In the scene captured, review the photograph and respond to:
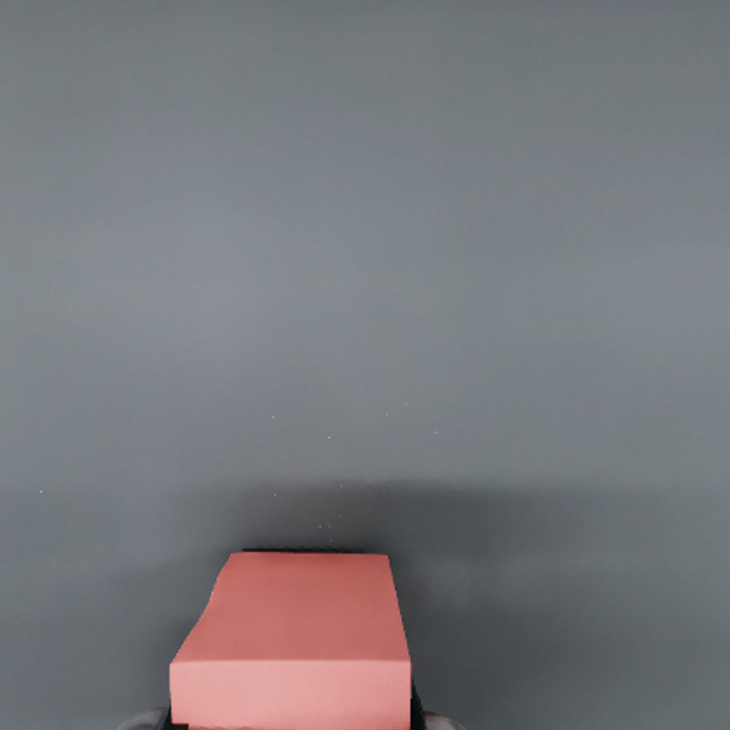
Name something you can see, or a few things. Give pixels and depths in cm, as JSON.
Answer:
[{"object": "red block", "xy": [273, 685], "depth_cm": 8.7}]

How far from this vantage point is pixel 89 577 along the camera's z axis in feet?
0.46

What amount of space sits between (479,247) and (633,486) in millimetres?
106

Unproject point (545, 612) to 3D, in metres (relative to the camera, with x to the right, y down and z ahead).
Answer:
(0.069, 0.104, 0.161)

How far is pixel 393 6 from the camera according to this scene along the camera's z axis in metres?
0.15

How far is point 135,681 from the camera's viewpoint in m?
0.14

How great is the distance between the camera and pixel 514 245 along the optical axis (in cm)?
15.6

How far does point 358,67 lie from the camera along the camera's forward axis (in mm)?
148

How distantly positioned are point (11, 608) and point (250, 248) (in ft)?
0.56

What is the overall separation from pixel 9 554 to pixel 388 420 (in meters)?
0.16

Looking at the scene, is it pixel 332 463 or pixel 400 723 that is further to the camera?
pixel 332 463

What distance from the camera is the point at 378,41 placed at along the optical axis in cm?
14.9

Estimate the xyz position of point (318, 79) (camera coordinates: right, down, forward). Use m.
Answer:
(-0.018, -0.084, 0.147)

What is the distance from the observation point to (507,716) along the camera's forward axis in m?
0.16

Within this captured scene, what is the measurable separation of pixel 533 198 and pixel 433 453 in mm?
91

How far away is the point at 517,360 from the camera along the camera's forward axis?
6.18 inches
